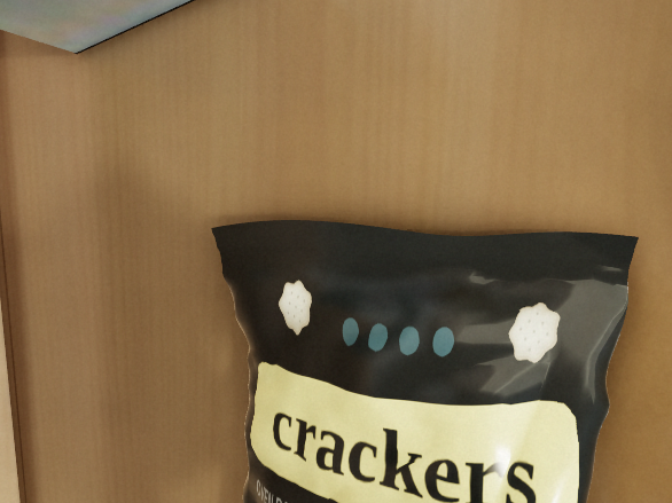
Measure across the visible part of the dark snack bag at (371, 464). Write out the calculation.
Physical size ~ 8.9 cm
Edges: (247, 464), (593, 464)
Apparent size = 593 - 247 = 346 px
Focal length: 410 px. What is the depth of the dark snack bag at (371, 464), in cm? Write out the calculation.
Depth = focal length * physical size / apparent size = 410 * 8.9 / 346 = 10.5 cm
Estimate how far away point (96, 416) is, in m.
0.197
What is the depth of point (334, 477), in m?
0.100
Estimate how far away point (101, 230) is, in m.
0.178
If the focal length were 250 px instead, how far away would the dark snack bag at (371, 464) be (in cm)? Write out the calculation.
Depth = focal length * physical size / apparent size = 250 * 8.9 / 346 = 6.4 cm
